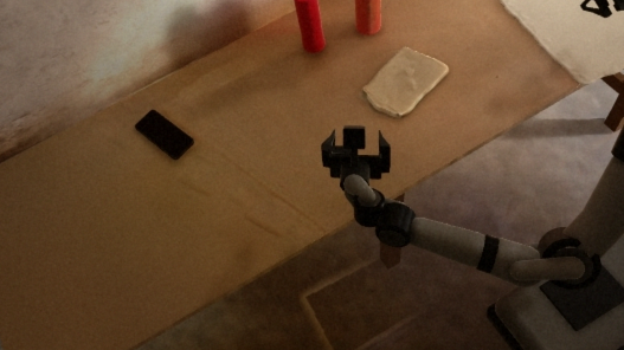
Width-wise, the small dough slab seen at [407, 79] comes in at 0.13 m.
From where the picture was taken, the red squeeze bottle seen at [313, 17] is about 1.58 m away.
